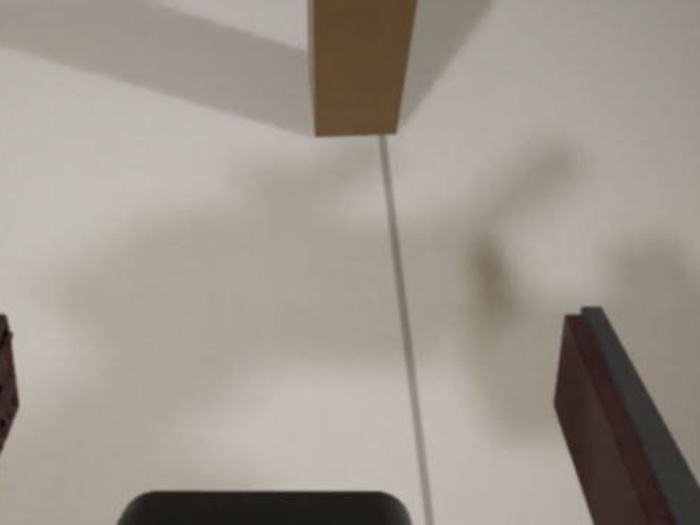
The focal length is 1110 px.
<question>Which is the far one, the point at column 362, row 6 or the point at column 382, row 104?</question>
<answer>point at column 382, row 104</answer>
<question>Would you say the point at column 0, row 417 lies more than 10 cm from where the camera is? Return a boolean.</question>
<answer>True</answer>
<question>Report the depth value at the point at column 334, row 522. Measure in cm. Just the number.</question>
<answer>8.3</answer>
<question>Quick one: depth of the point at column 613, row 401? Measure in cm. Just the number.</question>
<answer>16.8</answer>
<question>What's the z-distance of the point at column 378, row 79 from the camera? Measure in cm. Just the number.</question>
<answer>74.0</answer>
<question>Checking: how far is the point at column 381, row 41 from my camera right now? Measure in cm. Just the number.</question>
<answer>69.0</answer>
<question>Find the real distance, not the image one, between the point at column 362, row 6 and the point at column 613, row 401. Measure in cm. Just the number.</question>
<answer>51.0</answer>
